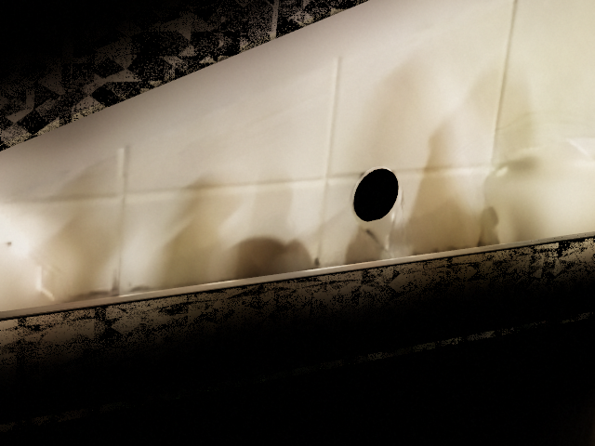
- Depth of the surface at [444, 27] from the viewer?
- About 1163 mm from the camera.
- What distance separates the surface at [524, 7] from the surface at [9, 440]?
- Approximately 650 mm.
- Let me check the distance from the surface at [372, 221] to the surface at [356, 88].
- About 139 mm.
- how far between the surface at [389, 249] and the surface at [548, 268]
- It's about 228 mm.
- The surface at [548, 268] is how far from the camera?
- The surface at [548, 268] sits about 1336 mm away.
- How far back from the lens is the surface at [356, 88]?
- Its depth is about 1123 mm.
